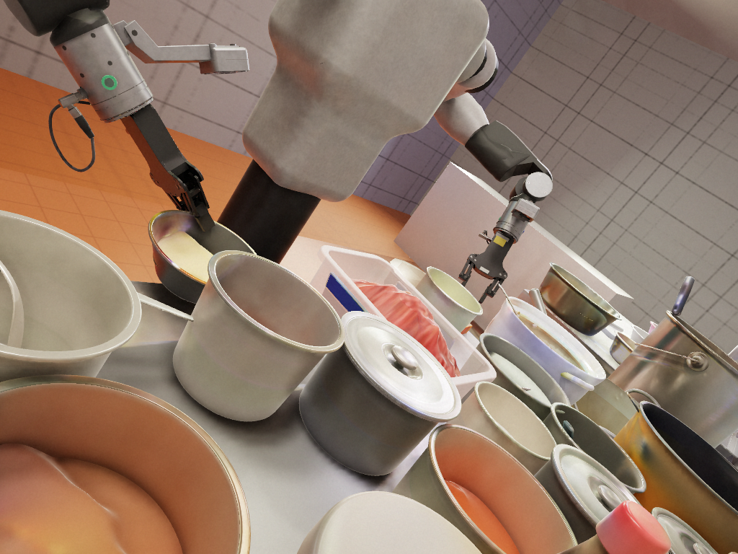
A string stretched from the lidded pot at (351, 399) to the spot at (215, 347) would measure 13.0 cm.
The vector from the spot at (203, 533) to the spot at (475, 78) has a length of 84.7 cm.
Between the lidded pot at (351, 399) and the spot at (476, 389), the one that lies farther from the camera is the spot at (476, 389).
